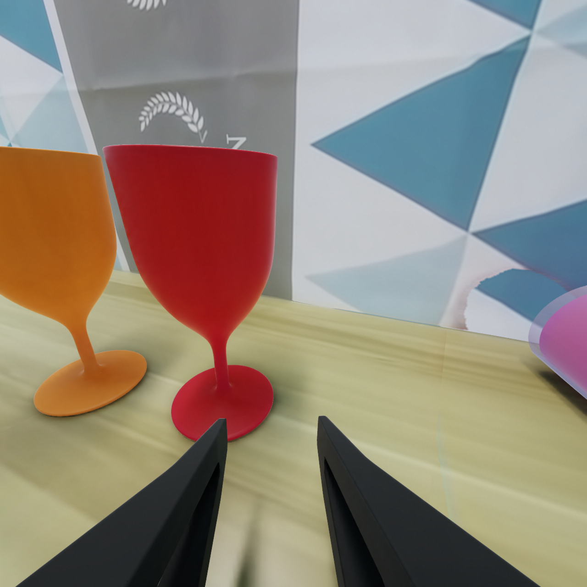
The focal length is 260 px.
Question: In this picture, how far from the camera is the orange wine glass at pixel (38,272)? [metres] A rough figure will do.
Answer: 0.15 metres

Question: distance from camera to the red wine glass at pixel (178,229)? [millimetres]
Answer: 111 millimetres

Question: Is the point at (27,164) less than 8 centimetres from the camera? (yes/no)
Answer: no

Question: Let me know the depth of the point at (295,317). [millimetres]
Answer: 325 millimetres

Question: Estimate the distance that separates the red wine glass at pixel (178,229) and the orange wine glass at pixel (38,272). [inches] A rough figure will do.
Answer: 4 inches

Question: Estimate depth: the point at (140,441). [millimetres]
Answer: 169 millimetres

